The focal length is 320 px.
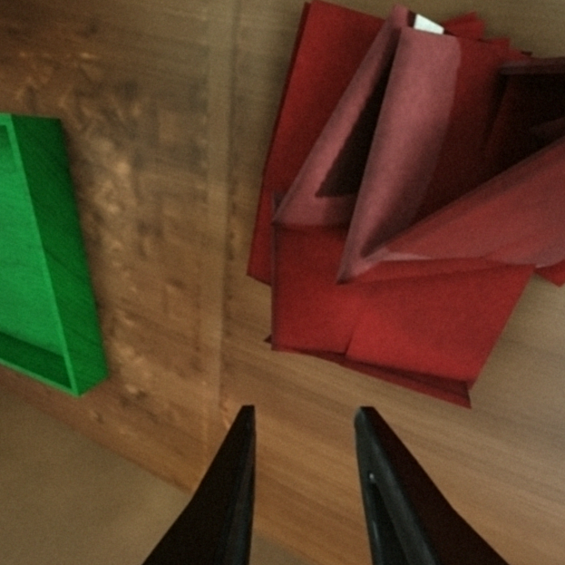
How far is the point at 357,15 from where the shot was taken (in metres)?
0.136

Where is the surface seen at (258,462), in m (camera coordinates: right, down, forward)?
(-0.025, 0.191, 0.340)

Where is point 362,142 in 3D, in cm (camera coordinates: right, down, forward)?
(3.2, -5.5, 12.6)

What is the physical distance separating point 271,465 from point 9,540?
297 millimetres

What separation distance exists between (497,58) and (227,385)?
0.303 metres

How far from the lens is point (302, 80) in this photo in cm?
15.1

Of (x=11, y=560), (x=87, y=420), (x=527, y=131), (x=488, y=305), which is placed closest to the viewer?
(x=527, y=131)

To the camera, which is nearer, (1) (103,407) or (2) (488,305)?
(2) (488,305)

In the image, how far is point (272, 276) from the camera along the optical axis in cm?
15.5

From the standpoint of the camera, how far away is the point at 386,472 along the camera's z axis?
0.069 m

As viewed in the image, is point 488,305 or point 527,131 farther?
point 488,305

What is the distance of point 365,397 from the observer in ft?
0.852

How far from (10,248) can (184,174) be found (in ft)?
0.858

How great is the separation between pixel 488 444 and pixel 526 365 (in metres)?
0.072

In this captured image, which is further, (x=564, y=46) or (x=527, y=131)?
(x=564, y=46)

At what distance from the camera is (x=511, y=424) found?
0.729ft

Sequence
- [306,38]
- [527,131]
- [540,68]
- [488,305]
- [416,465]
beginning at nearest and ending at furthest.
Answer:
1. [416,465]
2. [540,68]
3. [527,131]
4. [306,38]
5. [488,305]

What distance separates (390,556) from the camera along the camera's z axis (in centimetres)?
7.5

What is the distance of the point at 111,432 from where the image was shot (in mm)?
434

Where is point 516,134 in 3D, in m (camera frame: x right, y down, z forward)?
(0.088, -0.056, 0.120)

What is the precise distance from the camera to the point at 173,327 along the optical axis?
0.315m

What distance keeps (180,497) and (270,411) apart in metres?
0.222

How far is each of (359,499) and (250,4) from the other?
0.398 meters
